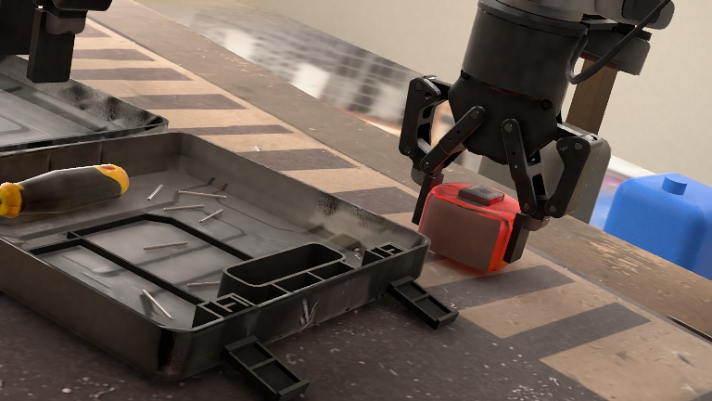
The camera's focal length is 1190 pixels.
(1) Compute the depth of the red tape measure at (x=476, y=228) in camera coordinates. Report lengths in m.
Solution: 0.828 metres
(2) Compute the depth of pixel (x=284, y=191) in camera coordinates. Report lengths in m.
Solution: 0.850 metres
(3) Compute the depth of pixel (x=602, y=34) in camera coordinates. Report lengths in m.
Solution: 0.858 metres
(4) Compute the depth of pixel (x=18, y=28) in camera coordinates. Report lengths in m.
Solution: 0.639 metres
(5) Compute the depth of pixel (x=563, y=31) in camera coordinates. Report lengths in m.
Solution: 0.783 metres
(6) Compute the depth of pixel (x=57, y=293) in camera coordinates. Report lengths in m.
Solution: 0.614 metres
